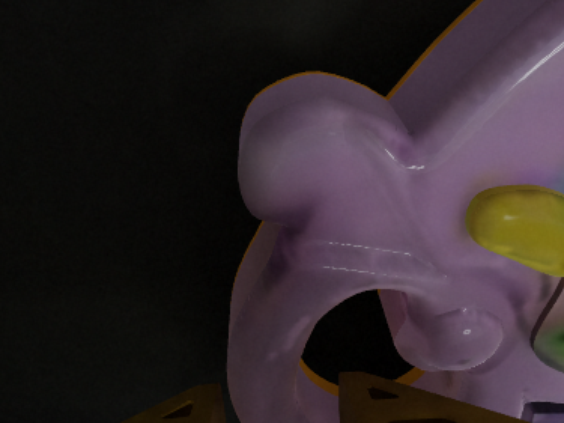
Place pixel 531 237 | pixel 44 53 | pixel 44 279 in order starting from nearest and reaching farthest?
1. pixel 531 237
2. pixel 44 53
3. pixel 44 279

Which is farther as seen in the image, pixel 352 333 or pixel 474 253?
pixel 352 333

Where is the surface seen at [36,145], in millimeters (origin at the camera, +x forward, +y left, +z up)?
(102, 52, 14)

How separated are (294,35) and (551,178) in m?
0.054

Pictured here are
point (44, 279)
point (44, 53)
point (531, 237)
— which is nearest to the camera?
point (531, 237)

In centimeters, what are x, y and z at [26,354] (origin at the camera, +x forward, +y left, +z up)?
(12.8, 7.0, -3.9)

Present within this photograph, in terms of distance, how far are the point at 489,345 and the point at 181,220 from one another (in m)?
0.070

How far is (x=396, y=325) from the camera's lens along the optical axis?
0.084 m

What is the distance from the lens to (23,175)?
0.343ft

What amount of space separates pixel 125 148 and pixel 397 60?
5.9 centimetres

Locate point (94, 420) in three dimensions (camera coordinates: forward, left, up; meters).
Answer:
(0.140, 0.057, -0.063)

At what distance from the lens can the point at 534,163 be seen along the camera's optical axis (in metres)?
0.061

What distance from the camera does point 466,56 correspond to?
0.060 m

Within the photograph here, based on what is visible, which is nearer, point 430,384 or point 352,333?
point 430,384

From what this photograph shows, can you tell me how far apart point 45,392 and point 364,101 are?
0.411 feet

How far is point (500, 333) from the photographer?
2.99 inches

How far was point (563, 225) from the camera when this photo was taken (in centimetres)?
6.1

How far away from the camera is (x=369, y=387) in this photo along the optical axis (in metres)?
0.083

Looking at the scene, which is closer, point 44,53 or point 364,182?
point 364,182

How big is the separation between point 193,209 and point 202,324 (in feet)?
0.111

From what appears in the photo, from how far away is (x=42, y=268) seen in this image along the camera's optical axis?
0.115m

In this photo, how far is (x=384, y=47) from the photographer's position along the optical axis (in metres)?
0.094

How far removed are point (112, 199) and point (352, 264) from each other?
0.063 meters
